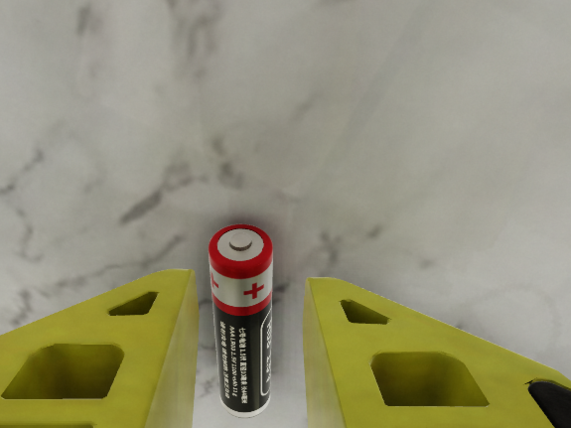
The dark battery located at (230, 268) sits 0.09 metres from the camera.
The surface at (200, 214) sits 0.10 metres from the camera.
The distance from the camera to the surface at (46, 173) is 0.10 metres.
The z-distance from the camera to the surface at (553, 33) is 0.07 metres.
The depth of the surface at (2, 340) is 0.07 metres.
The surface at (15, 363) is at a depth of 0.06 metres.
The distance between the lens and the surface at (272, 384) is 0.13 metres.
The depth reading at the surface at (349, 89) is 0.08 metres.
